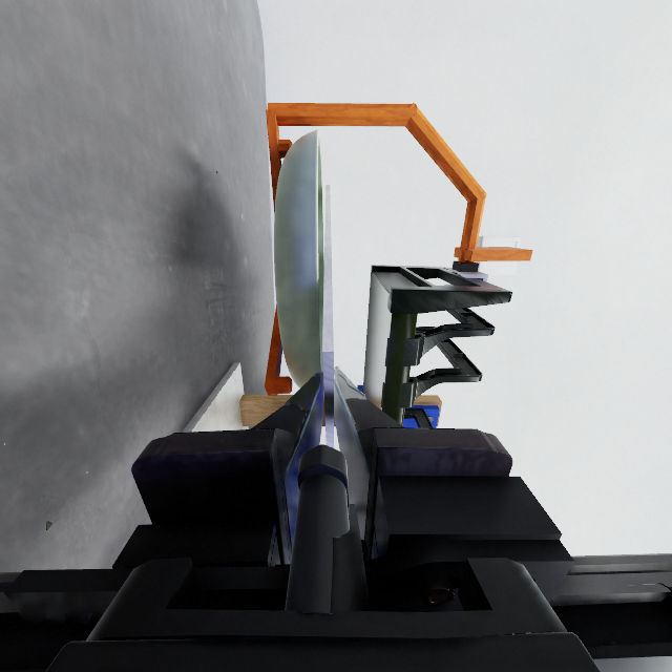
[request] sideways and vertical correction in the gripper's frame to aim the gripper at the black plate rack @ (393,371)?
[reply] right: 4.6 cm, down: 2.7 cm
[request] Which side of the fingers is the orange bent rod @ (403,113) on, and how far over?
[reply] right: 5.0 cm
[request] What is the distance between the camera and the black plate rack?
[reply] about 19.5 cm
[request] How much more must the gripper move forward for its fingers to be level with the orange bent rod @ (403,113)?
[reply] about 10.4 cm
